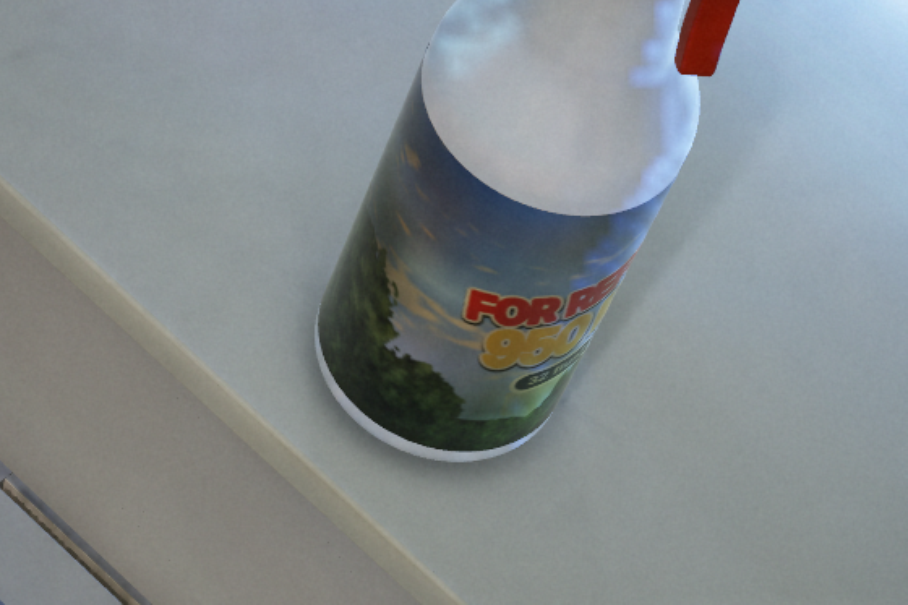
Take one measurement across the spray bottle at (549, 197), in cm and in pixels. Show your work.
True size ≈ 8.4 cm
Edge pixels: (395, 120), (641, 244)
Size in the image = √((641 - 395)² + (244 - 120)²) = 275 px
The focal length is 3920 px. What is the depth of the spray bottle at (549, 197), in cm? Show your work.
Distance = focal length · true size / size in the image = 3920 · 8.4 / 275 = 119.7 cm
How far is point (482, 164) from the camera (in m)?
1.16
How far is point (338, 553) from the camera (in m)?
1.32
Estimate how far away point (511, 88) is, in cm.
115.5
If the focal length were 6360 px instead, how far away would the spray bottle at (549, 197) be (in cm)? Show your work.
Distance = focal length · true size / size in the image = 6360 · 8.4 / 275 = 194.3 cm
